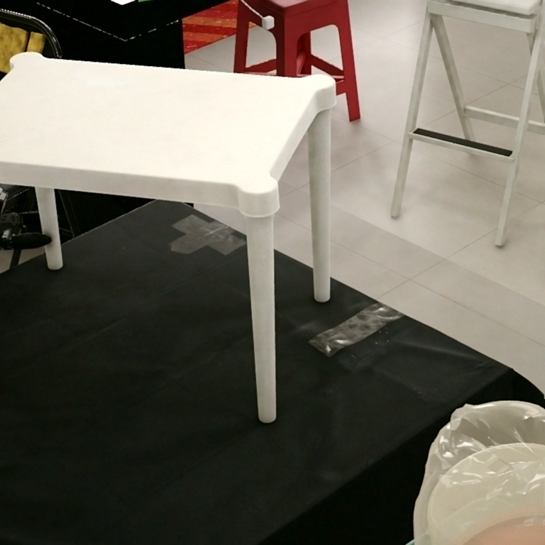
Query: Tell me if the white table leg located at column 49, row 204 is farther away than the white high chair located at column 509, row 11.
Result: no
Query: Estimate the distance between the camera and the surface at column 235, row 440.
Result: about 7.7 ft
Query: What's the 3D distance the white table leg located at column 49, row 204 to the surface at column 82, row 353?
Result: about 1.1 ft
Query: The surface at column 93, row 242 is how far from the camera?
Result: about 9.5 ft
